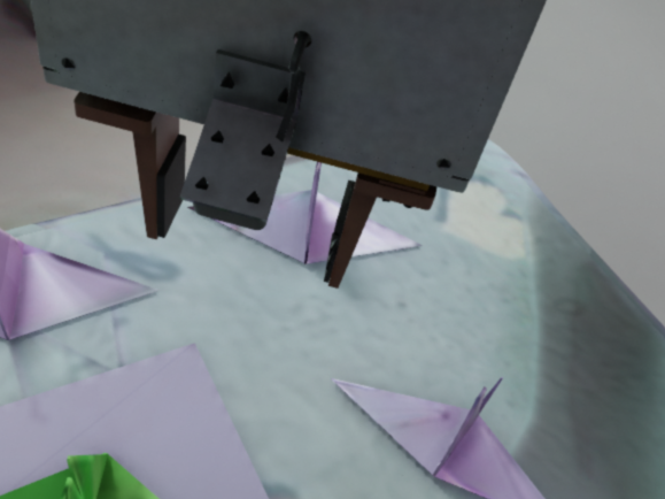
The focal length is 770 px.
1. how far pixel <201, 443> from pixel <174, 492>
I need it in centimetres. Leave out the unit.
2.8
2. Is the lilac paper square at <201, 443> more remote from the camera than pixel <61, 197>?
no
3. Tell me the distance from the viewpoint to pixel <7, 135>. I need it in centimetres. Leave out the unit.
117.7
